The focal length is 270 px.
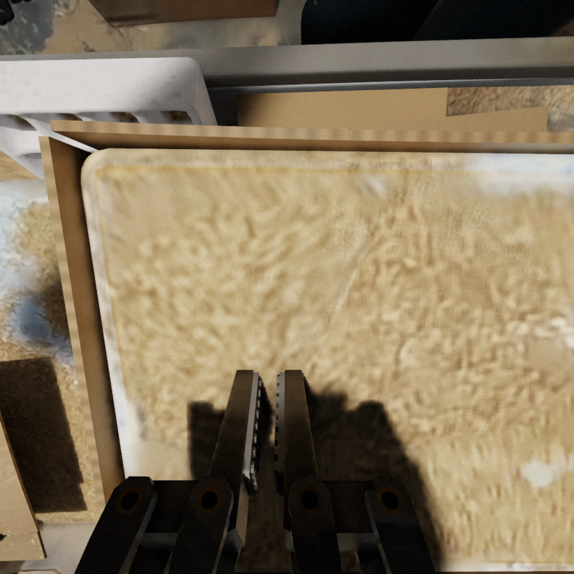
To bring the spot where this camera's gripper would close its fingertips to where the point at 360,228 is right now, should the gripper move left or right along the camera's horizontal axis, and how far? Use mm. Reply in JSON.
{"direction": "right", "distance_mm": 32}

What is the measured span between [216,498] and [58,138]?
1.333 ft

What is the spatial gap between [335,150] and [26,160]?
1.396ft

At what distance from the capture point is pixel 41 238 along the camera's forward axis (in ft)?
0.99

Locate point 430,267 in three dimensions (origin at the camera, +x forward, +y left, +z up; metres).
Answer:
(0.097, -0.051, 0.007)

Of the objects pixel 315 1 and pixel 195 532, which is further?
pixel 315 1

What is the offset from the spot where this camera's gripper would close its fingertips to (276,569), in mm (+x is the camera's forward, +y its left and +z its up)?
(3, -2, -102)

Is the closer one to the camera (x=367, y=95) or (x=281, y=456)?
(x=281, y=456)

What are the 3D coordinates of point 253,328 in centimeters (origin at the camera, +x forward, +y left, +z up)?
(10.1, 1.2, -1.5)

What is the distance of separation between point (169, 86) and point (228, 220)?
265 mm

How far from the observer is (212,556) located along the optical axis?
61mm

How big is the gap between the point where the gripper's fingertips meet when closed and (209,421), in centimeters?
3.7

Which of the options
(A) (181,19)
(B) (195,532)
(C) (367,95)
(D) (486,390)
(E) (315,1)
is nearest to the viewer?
(B) (195,532)

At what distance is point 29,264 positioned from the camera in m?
0.31

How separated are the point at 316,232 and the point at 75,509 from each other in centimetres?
53.6

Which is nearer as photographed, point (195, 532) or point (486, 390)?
point (195, 532)

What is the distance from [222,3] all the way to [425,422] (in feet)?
3.91

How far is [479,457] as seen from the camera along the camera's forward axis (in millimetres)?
117

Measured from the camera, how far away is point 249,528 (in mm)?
122

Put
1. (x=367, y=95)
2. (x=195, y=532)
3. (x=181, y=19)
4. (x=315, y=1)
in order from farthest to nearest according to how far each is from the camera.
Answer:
(x=181, y=19) > (x=315, y=1) > (x=367, y=95) > (x=195, y=532)

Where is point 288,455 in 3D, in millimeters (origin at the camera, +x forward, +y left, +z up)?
(81, 0, -50)

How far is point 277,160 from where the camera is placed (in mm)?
90

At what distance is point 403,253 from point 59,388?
0.43m

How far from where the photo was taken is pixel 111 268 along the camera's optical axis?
0.10 metres

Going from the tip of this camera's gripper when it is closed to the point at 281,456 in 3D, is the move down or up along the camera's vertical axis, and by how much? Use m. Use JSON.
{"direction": "down", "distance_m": 0.020}

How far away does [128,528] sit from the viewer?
0.07m

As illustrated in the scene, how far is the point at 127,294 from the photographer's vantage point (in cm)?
9.8
